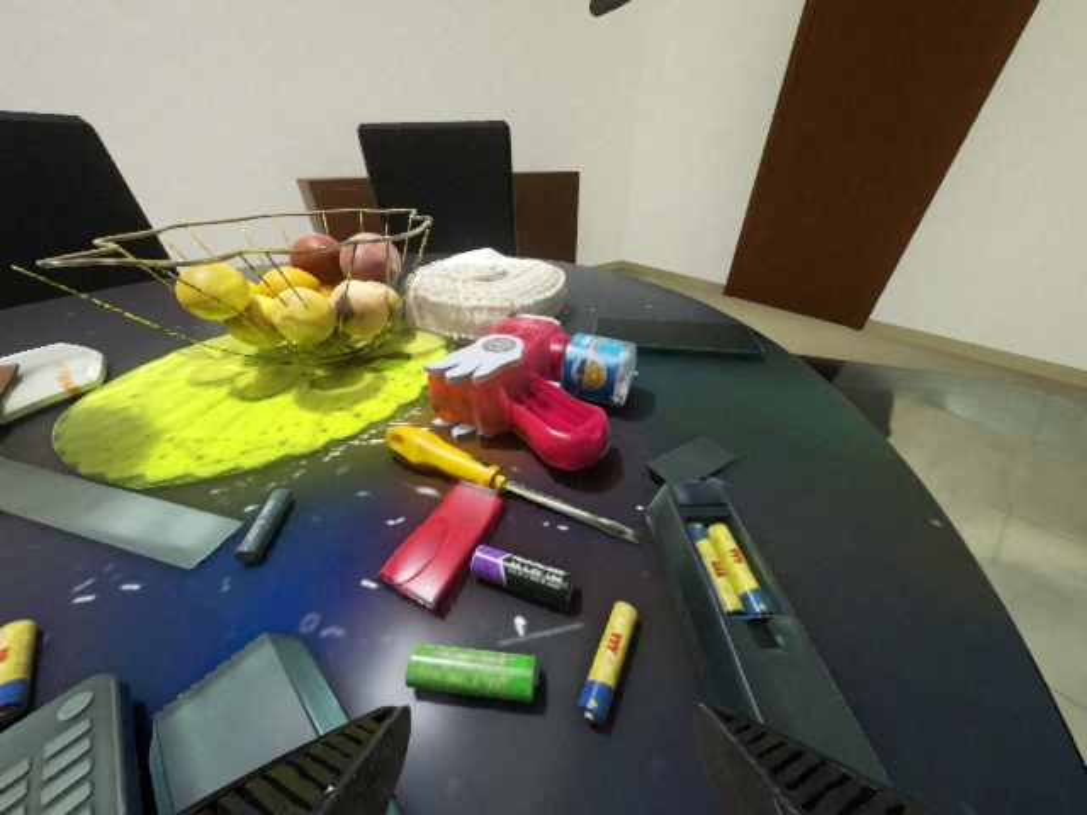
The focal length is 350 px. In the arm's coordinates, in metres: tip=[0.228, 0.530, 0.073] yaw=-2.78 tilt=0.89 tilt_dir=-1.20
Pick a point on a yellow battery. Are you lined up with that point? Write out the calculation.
Yellow battery: at (597, 702)
Spot straight below the gripper: (551, 765)
Error right in the image ≈ 0.016 m
Error up in the image ≈ 0.014 m
Image right, in the arm's axes = (cos(yaw), sin(yaw)) = (cos(-2.78), sin(-2.78)) = (-0.935, -0.354)
Image up, in the arm's axes = (-sin(yaw), cos(yaw)) = (0.354, -0.935)
Move = error right × image right + error up × image up = 0.016 × (-0.935, -0.354) + 0.014 × (0.354, -0.935) = (-0.010, -0.019) m
Goal = tip + move = (0.228, 0.530) + (-0.010, -0.019) = (0.218, 0.511) m
Length of the move = √((-0.010)² + (-0.019)²) = 0.021 m
Lined up (within 0.02 m)? 0.021 ≥ 0.02, so no
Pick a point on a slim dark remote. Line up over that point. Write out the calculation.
Slim dark remote: at (734, 666)
Spot straight below the gripper: (551, 765)
Error right in the image ≈ 0.066 m
Error up in the image ≈ 0.021 m
Image right, in the arm's axes = (cos(yaw), sin(yaw)) = (cos(-2.78), sin(-2.78)) = (-0.935, -0.354)
Image up, in the arm's axes = (-sin(yaw), cos(yaw)) = (0.354, -0.935)
Move = error right × image right + error up × image up = 0.066 × (-0.935, -0.354) + 0.021 × (0.354, -0.935) = (-0.054, -0.043) m
Goal = tip + move = (0.228, 0.530) + (-0.054, -0.043) = (0.174, 0.487) m
Length of the move = √((-0.054)² + (-0.043)²) = 0.069 m
Lined up before the move (within 0.02 m)? 0.069 ≥ 0.02, so no
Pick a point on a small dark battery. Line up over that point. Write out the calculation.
Small dark battery: at (265, 522)
Spot straight below the gripper: (551, 765)
Error right in the image ≈ -0.157 m
Error up in the image ≈ 0.095 m
Image right, in the arm's axes = (cos(yaw), sin(yaw)) = (cos(-2.78), sin(-2.78)) = (-0.935, -0.354)
Image up, in the arm's axes = (-sin(yaw), cos(yaw)) = (0.354, -0.935)
Move = error right × image right + error up × image up = -0.157 × (-0.935, -0.354) + 0.095 × (0.354, -0.935) = (0.180, -0.033) m
Goal = tip + move = (0.228, 0.530) + (0.180, -0.033) = (0.408, 0.497) m
Length of the move = √(0.180² + (-0.033)²) = 0.183 m
Lined up before the move (within 0.02 m)? 0.183 ≥ 0.02, so no
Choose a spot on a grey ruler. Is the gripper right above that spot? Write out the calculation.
Grey ruler: at (68, 494)
Spot straight below the gripper: (551, 765)
Error right in the image ≈ -0.304 m
Error up in the image ≈ 0.123 m
Image right, in the arm's axes = (cos(yaw), sin(yaw)) = (cos(-2.78), sin(-2.78)) = (-0.935, -0.354)
Image up, in the arm's axes = (-sin(yaw), cos(yaw)) = (0.354, -0.935)
Move = error right × image right + error up × image up = -0.304 × (-0.935, -0.354) + 0.123 × (0.354, -0.935) = (0.328, -0.007) m
Goal = tip + move = (0.228, 0.530) + (0.328, -0.007) = (0.556, 0.523) m
Length of the move = √(0.328² + (-0.007)²) = 0.328 m
Lined up (within 0.02 m)? 0.328 ≥ 0.02, so no
